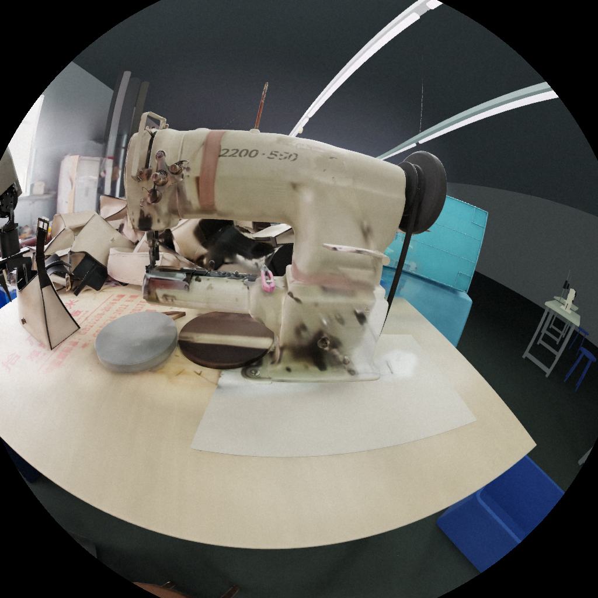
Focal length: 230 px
[request] Depth estimate for point (211,257), please. A rough figure will do. Reply in plain English.
[reply] 67 centimeters or so.
[request] Give the depth of the grey round disc at pixel (115,341) relative to the camera. A rough figure will do. Reply in plain English.
[reply] Its depth is about 33 centimeters.
[request] how far away is point (197,358) from the camera in this shot
A rough figure will do. Reply in plain English.
[reply] Maybe 36 centimeters.
